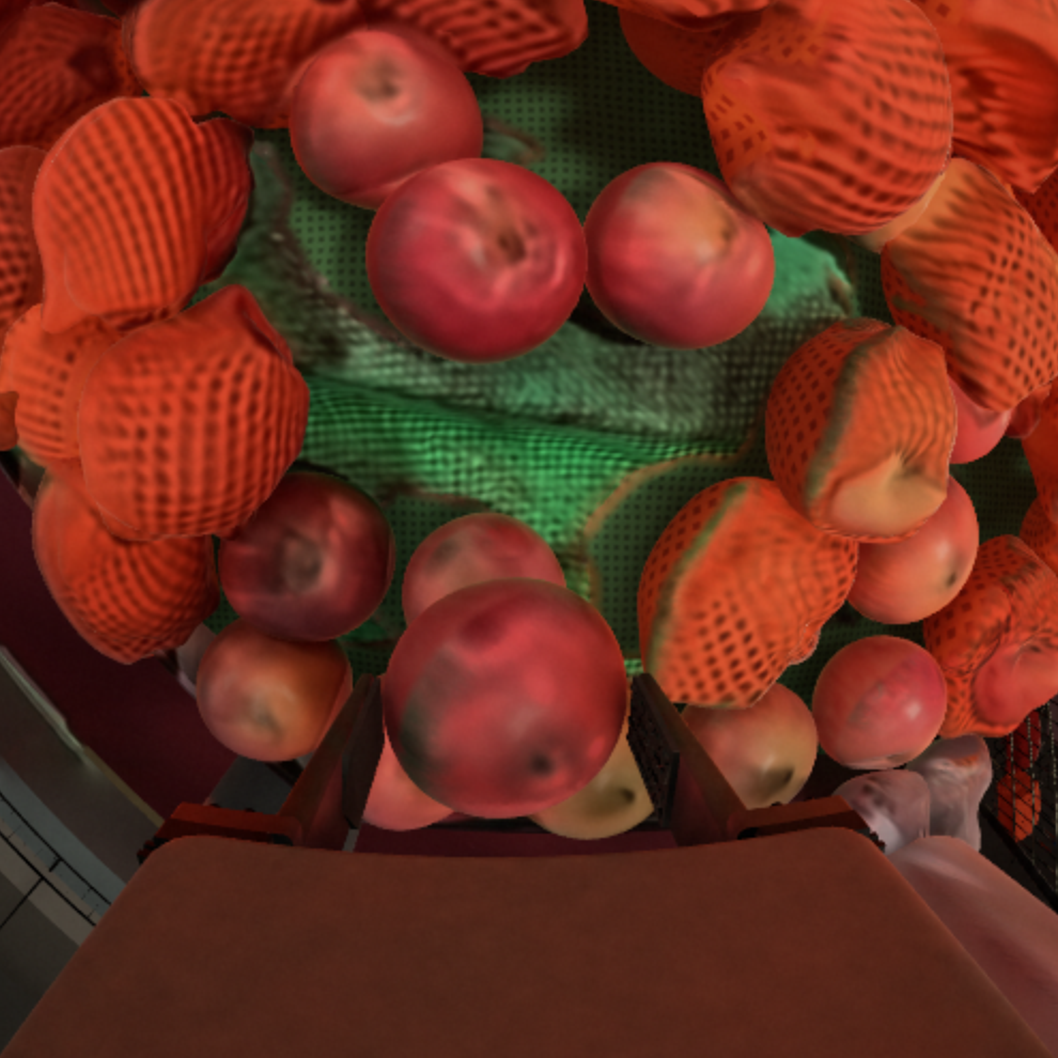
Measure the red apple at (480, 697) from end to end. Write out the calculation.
Actual span: about 7.6 cm
Edge pixels: (383, 697), (626, 697)
Span in the image = 626 - 383 = 243 px
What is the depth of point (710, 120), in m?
0.182
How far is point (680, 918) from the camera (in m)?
0.076
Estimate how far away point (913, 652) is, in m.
0.265
